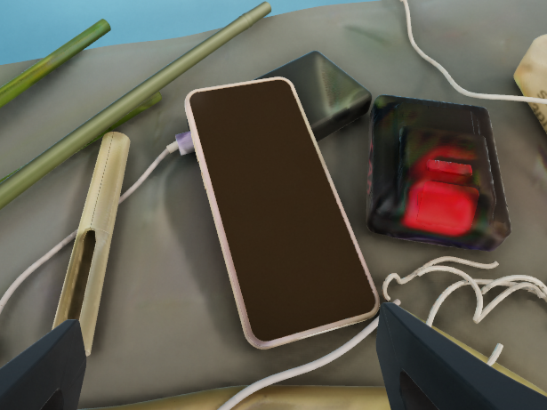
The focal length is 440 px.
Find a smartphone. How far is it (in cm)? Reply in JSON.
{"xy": [320, 285], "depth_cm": 25.3}
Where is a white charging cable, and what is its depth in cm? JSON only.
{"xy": [352, 342], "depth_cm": 23.2}
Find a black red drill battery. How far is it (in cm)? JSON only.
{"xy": [426, 188], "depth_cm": 26.0}
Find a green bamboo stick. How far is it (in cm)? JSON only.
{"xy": [14, 88], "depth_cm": 34.6}
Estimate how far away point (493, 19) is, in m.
0.430
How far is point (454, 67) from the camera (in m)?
0.392
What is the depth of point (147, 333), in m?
0.255
